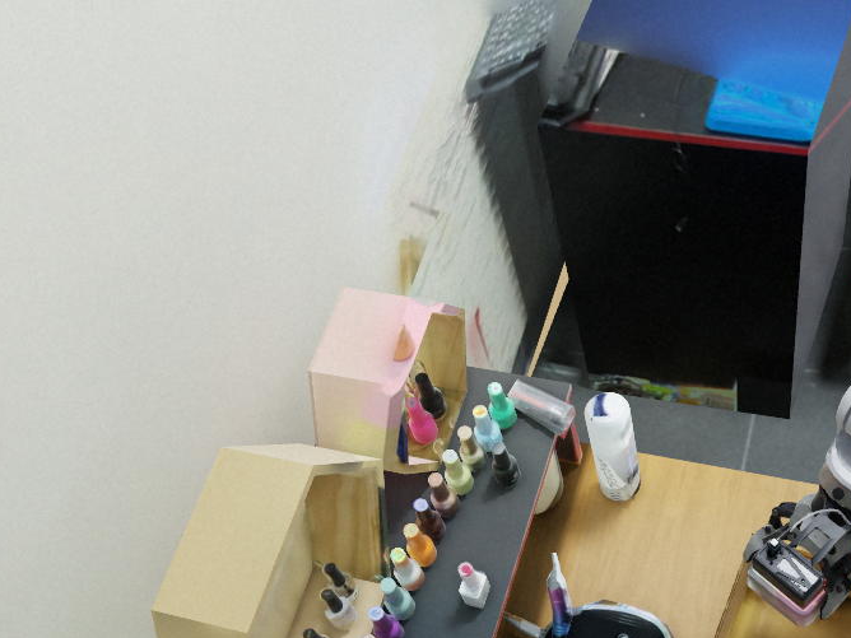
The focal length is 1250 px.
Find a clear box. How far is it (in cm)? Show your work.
Position in the image: (535, 409)
Opposite edges: (512, 386), (571, 424)
Size in the image = sqrt((571 - 512)^2 + (424 - 386)^2) = 70 px
Physical size ≈ 8.7 cm
Depth = focal length * physical size / size in the image = 1250 * 8.7 / 70 = 155.4 cm
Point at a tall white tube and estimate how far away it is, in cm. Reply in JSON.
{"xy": [609, 450], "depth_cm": 149.7}
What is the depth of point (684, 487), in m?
1.618
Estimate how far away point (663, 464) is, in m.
1.638
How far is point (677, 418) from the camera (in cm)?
259.8
